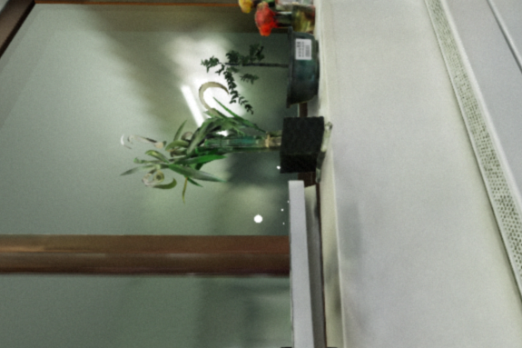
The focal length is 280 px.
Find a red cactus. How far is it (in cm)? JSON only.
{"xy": [304, 19], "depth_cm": 61.5}
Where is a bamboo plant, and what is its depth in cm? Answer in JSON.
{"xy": [300, 158], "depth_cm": 43.4}
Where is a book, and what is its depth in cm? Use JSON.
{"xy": [300, 304], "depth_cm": 14.6}
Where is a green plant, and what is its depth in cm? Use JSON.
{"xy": [302, 64], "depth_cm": 48.3}
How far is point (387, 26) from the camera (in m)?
0.472
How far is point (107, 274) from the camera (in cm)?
49.8
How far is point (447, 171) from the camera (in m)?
0.352
